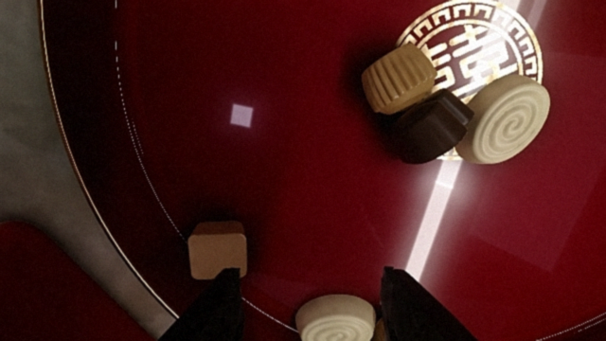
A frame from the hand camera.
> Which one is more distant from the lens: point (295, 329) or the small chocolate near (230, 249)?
Point (295, 329).
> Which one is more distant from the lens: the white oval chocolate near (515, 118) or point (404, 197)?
Point (404, 197).
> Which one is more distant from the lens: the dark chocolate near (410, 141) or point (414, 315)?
The dark chocolate near (410, 141).
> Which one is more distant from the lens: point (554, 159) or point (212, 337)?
Point (554, 159).
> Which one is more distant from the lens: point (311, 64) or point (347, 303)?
Point (347, 303).
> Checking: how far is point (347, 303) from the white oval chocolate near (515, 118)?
10.7 cm.
